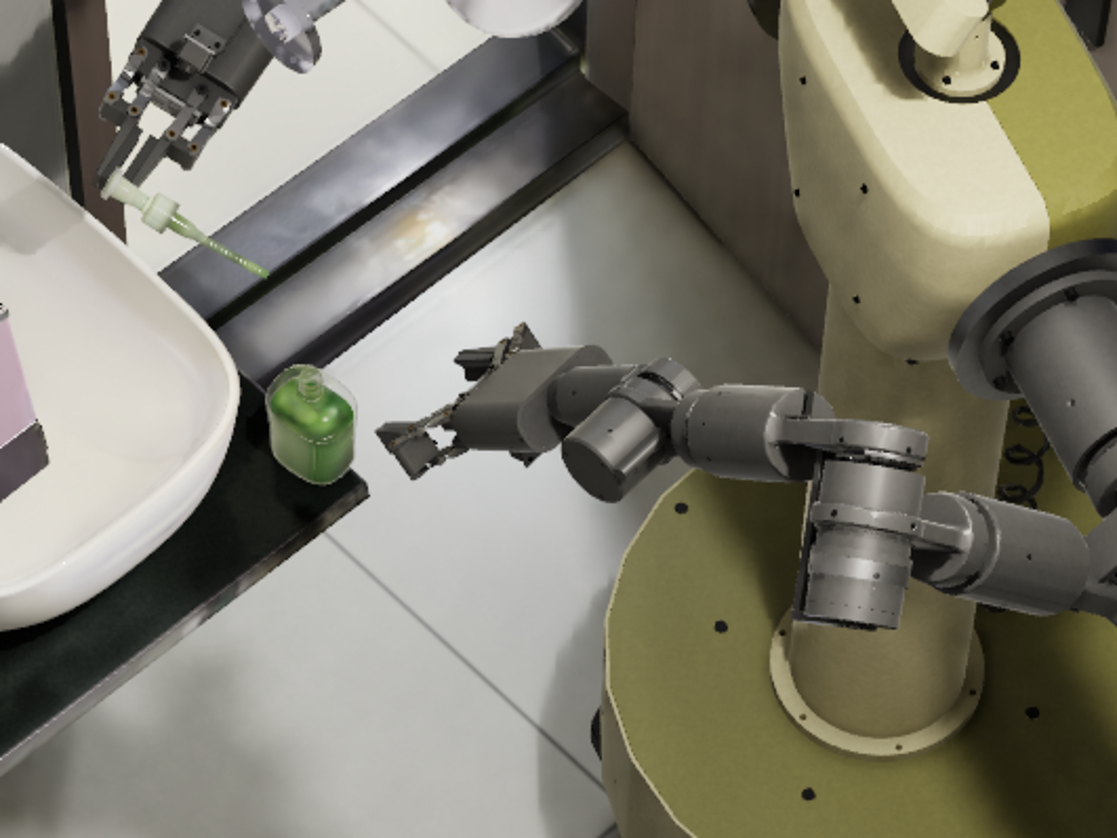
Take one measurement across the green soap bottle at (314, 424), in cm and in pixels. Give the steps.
Physical size ≈ 7.1 cm
Endpoints: (269, 424), (357, 424)
Size in pixels = 357 - 269 = 88 px
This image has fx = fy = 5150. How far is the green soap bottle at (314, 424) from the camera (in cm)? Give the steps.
Depth = focal length × physical size / size in pixels = 5150 × 7.1 / 88 = 415.5 cm
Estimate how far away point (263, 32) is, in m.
2.715
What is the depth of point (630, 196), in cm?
525.7
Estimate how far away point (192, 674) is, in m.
4.922
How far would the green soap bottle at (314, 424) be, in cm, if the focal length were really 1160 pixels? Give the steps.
Depth = focal length × physical size / size in pixels = 1160 × 7.1 / 88 = 93.6 cm
